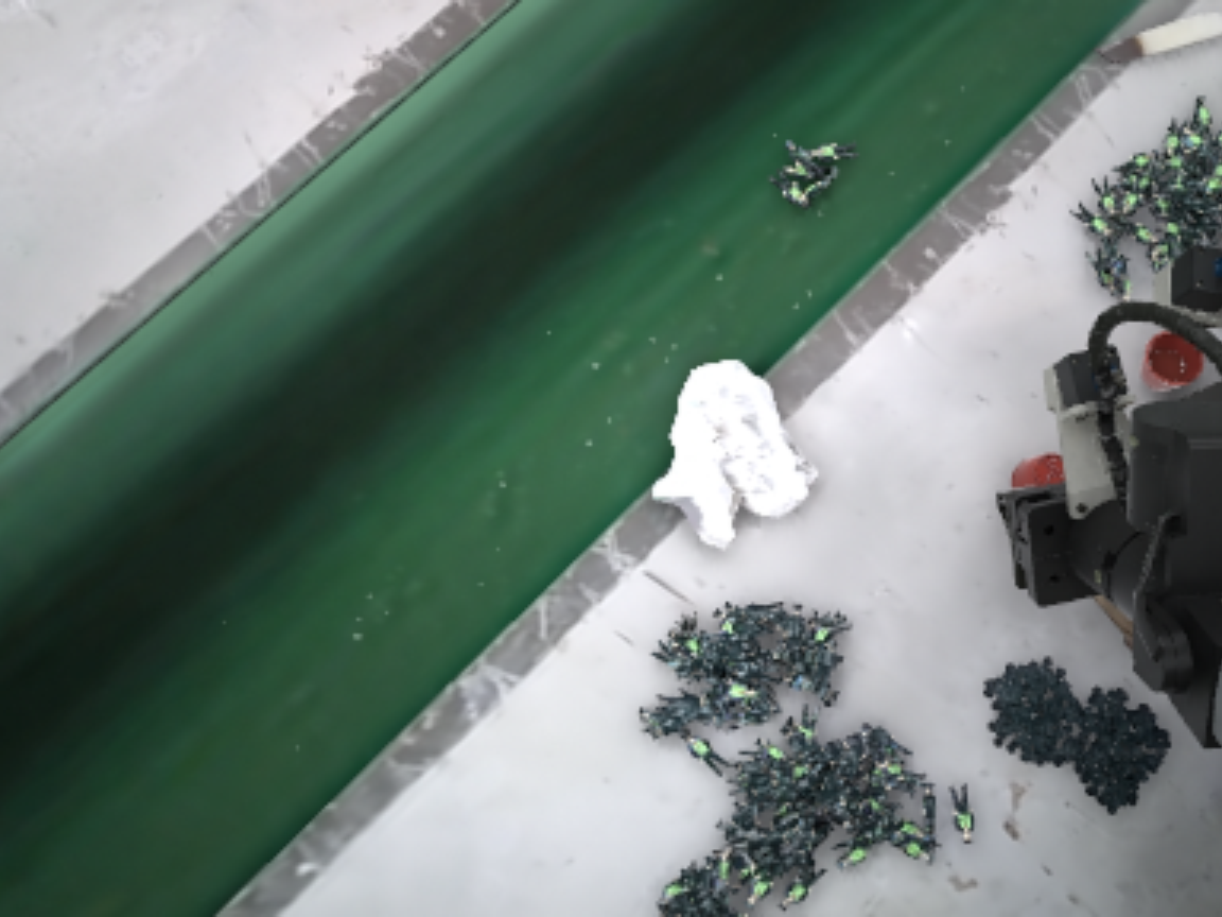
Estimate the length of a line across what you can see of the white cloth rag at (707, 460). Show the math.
Real size ≈ 9.6 cm
Opposite edges: (655, 490), (779, 419)
Size in the image = √((779 - 655)² + (490 - 419)²) = 143 px
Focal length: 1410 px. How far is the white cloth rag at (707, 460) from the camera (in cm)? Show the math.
Distance from the camera = focal length × real size / size in the image = 1410 × 9.6 / 143 = 94.7 cm
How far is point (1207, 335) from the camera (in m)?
0.653
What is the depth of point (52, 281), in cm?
98.5
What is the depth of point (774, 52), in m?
1.044
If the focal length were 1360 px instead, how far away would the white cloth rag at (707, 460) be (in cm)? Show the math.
Distance from the camera = focal length × real size / size in the image = 1360 × 9.6 / 143 = 91.3 cm
